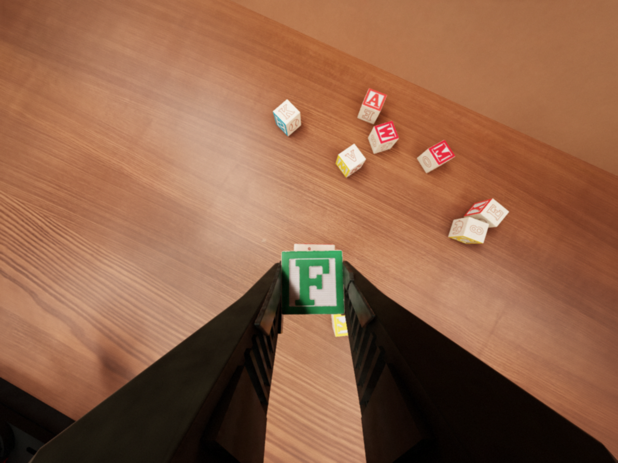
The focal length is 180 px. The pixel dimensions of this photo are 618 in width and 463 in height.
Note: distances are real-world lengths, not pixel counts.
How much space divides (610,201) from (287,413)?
0.609m

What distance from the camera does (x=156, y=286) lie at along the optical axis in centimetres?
28.9

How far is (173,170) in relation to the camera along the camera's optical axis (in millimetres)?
305

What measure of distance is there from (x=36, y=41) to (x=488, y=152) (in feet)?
2.646

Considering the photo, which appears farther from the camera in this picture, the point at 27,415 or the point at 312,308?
the point at 27,415

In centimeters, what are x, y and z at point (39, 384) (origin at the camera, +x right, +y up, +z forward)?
(-40.5, -23.1, 27.8)

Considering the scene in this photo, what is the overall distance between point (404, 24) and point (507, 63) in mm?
144

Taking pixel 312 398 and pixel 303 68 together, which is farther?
pixel 303 68

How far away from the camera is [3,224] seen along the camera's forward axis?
299mm

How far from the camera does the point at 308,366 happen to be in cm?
27.8

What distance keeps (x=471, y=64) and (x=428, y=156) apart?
0.428ft

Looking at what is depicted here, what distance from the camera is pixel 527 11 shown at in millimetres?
197

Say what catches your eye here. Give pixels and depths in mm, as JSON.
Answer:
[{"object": "red letter block", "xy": [384, 133], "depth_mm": 277}, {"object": "white block", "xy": [348, 165], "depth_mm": 271}, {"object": "green topped letter block", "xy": [303, 292], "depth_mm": 87}]

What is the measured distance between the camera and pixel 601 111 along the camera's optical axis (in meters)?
0.240

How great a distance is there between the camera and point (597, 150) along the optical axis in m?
0.281

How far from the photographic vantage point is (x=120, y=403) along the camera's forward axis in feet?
0.099

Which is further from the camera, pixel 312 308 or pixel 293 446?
pixel 293 446

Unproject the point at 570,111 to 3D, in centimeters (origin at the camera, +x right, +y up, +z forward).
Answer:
(36.2, 16.6, 25.5)
